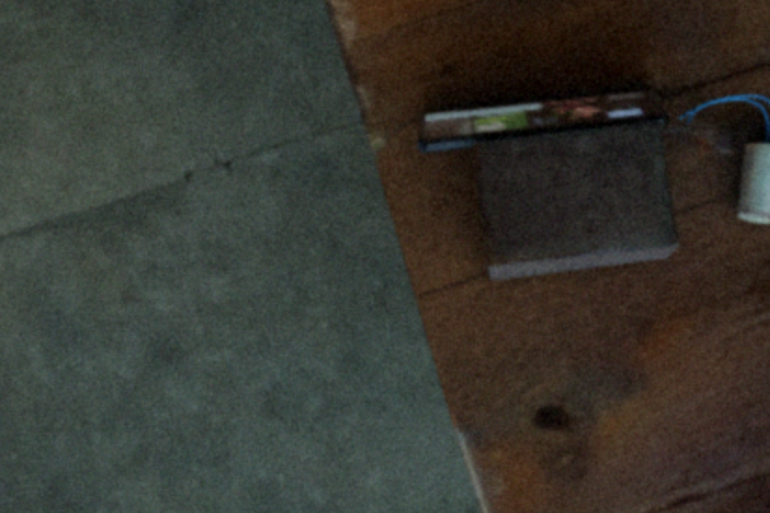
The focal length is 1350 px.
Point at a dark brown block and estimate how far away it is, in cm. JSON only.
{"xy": [582, 209], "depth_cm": 88.7}
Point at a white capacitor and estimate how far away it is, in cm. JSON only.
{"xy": [754, 187], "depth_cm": 94.3}
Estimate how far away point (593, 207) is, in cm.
88.7
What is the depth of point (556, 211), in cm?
88.7
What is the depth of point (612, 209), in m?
0.89
